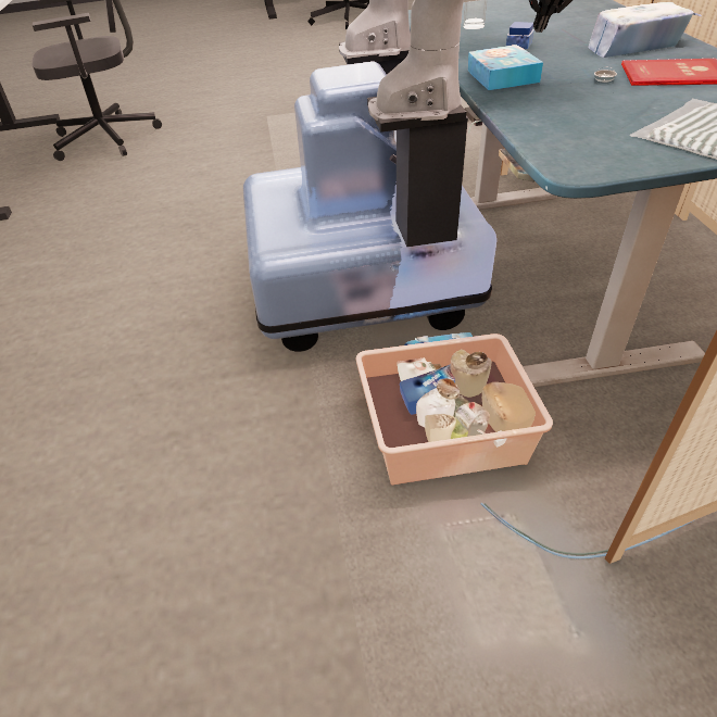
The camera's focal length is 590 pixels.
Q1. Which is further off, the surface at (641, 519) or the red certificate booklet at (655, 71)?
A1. the red certificate booklet at (655, 71)

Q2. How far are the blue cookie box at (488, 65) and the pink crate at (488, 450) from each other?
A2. 0.97 m

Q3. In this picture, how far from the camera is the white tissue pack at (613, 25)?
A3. 1.59 m

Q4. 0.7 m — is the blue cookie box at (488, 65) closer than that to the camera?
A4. no

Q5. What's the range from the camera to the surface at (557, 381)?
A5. 1.78 m

